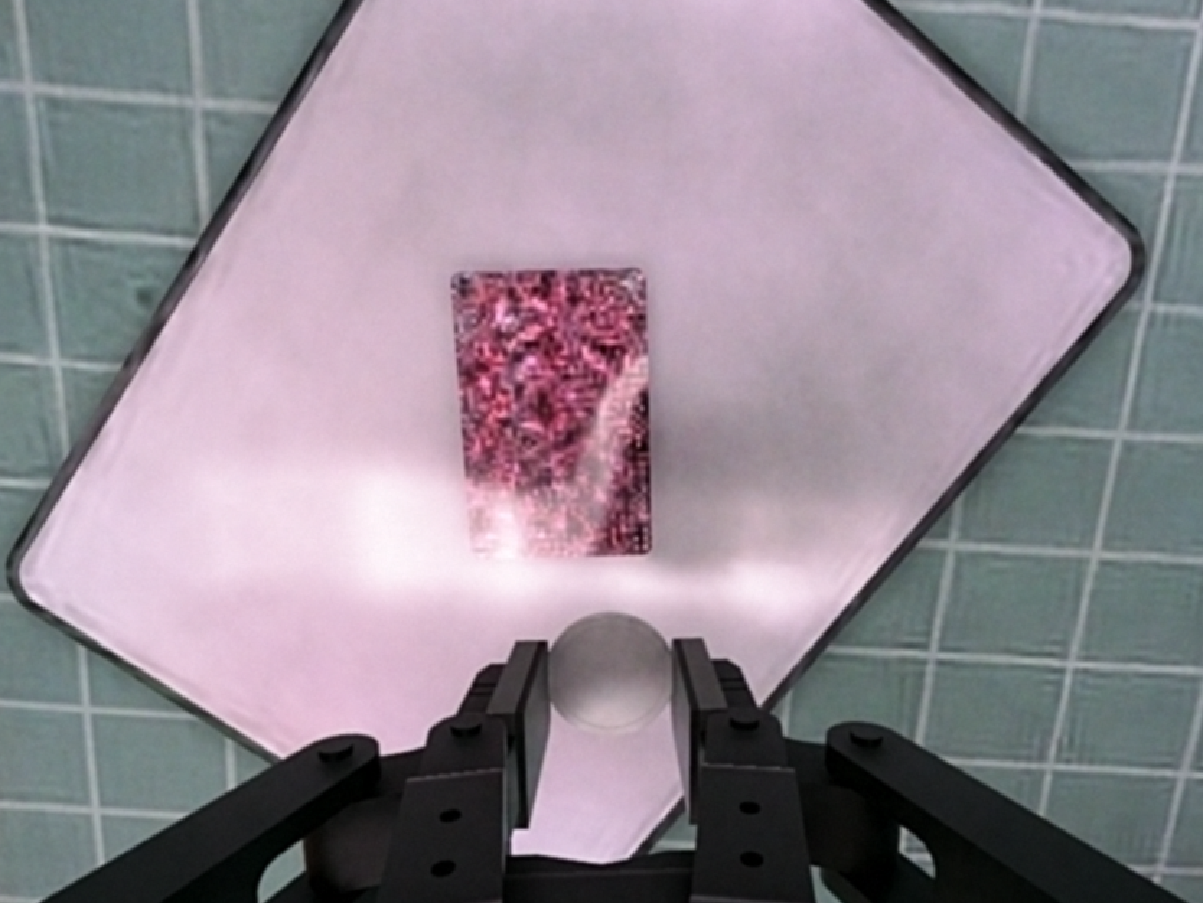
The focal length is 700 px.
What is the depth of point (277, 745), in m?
0.235
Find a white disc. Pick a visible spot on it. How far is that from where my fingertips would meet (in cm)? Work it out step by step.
Where the fingertips would meet: pixel (610, 693), depth ≈ 15.1 cm
White disc: pixel (613, 690), depth ≈ 15.5 cm
Forward = object depth − fingertip depth = 15.5 − 15.1 = 0.4 cm
Right of the fingertips ≈ 0.0 cm
Down from the fingertips ≈ 0.1 cm
Straight-line distance = √(forward² + right² + down²) = √(0.4² + 0.0² + 0.1²) = 0.4 cm
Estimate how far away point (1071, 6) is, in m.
0.196
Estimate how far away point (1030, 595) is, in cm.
23.1
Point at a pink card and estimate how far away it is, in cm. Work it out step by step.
Pixel: (571, 442)
Edge pixels: (548, 270), (554, 556)
Size in the image = √((554 − 548)² + (556 − 270)²) = 286 px
Physical size ≈ 8.6 cm
Distance = focal length × physical size / size in the image = 700 × 8.6 / 286 = 21.0 cm
